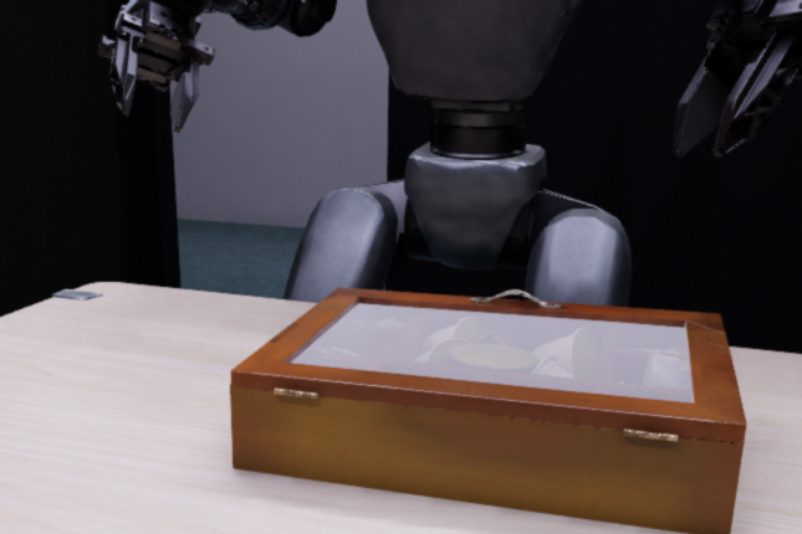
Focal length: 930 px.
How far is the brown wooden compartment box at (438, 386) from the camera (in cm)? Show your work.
Real span ≈ 25.7 cm
Opposite edges: (245, 359), (745, 429)
Span in the image = √((745 − 245)² + (429 − 359)²) = 505 px
Distance = focal length × real span / span in the image = 930 × 25.7 / 505 = 47.3 cm
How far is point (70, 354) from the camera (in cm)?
72.1
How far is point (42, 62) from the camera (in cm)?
209.1
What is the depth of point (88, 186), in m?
2.30
